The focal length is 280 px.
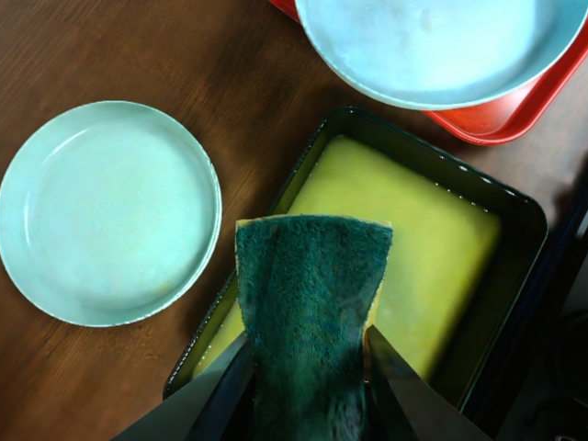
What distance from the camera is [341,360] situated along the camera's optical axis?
0.256 feet

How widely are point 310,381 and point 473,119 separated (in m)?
0.28

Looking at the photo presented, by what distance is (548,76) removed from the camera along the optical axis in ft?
0.83

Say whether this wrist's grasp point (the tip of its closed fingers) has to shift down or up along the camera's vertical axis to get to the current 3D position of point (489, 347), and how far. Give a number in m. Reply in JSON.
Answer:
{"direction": "down", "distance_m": 0.048}

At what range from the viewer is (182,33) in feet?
0.92

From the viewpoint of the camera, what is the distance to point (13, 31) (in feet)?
0.95

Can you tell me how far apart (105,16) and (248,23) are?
145 millimetres

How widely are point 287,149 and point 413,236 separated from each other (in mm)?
136

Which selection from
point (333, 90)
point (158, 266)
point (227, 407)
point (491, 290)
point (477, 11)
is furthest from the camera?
point (333, 90)

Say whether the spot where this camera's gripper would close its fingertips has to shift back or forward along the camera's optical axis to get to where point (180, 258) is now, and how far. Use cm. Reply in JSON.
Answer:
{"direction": "forward", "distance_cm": 15.1}

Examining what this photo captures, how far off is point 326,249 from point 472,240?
21.2cm

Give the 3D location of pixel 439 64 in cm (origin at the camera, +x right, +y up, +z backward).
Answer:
(9.8, 10.5, -18.8)

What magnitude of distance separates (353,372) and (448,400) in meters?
0.17

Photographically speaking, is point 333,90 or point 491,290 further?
point 333,90

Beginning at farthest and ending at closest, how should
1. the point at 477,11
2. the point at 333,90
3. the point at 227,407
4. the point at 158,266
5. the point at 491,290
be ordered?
1. the point at 333,90
2. the point at 158,266
3. the point at 491,290
4. the point at 477,11
5. the point at 227,407

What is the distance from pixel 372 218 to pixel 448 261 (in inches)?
2.83

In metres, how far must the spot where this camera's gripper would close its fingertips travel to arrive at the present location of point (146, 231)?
0.21

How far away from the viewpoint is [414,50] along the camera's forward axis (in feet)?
0.63

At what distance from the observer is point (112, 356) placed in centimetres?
24.8

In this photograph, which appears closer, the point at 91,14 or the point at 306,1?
the point at 306,1

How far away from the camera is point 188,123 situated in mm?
270

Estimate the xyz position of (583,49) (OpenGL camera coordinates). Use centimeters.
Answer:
(25.5, 15.0, -24.3)

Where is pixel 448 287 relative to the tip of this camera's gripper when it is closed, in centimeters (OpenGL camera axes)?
(12.2, -1.5, -13.7)

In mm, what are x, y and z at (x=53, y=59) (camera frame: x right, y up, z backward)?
(-238, 160, -285)

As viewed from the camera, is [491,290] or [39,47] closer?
[491,290]

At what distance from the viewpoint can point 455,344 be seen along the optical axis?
0.719 feet

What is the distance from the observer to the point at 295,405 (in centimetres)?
7.2
